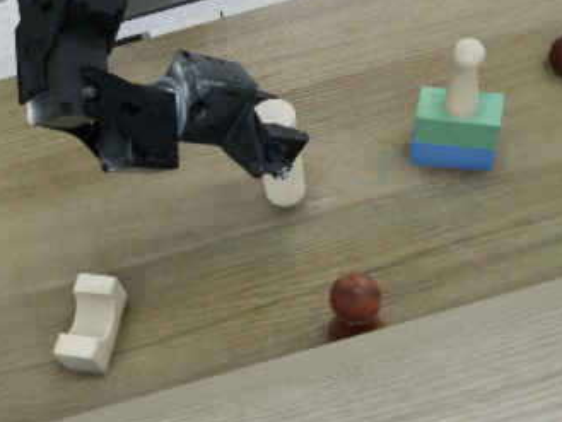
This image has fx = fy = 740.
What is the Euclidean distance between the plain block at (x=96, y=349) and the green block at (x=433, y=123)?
279 millimetres
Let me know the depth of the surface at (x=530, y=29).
635 millimetres
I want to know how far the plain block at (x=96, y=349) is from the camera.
489 millimetres
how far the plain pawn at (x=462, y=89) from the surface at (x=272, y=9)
245 millimetres
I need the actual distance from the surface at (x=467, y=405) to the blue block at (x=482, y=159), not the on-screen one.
253 millimetres
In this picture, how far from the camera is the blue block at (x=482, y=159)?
552 millimetres
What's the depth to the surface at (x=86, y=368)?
504 millimetres
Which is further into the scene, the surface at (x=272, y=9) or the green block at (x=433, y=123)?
the surface at (x=272, y=9)
